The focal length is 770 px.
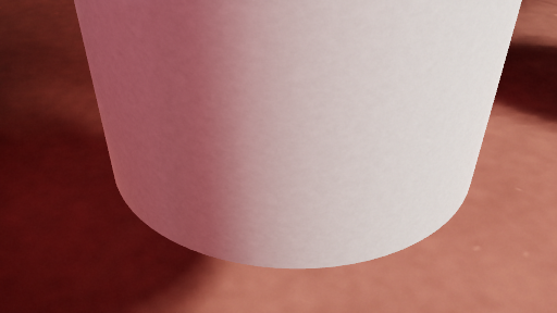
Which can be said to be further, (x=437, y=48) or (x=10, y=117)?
(x=10, y=117)

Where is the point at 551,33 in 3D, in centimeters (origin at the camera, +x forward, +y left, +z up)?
(76.0, -27.1, 12.3)

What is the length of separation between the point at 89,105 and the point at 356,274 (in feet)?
0.92

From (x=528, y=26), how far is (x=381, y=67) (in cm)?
56.9

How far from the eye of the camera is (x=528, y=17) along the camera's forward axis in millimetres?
790

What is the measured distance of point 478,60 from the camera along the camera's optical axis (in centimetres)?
28.0

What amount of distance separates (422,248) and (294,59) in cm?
26.5

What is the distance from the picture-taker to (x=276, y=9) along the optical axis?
0.24m

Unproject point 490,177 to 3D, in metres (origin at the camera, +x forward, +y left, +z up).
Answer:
(0.550, -0.152, -0.015)

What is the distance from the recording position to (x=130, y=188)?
1.083 feet

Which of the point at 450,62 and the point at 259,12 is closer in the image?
the point at 259,12

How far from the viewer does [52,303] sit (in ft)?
1.43

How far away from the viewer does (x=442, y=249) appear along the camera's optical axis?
0.48m

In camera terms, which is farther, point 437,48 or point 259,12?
point 437,48

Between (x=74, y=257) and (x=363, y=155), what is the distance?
25.5cm

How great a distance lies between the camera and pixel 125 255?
0.47 meters

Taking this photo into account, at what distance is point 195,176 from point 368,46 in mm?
86

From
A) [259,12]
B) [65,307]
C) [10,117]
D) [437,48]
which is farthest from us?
[10,117]

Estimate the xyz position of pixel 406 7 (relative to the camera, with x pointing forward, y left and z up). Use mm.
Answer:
(244, -41, 48)

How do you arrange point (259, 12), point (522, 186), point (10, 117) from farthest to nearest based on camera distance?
point (10, 117), point (522, 186), point (259, 12)

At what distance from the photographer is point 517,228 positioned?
50.2 cm

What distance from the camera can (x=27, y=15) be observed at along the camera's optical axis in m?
0.77
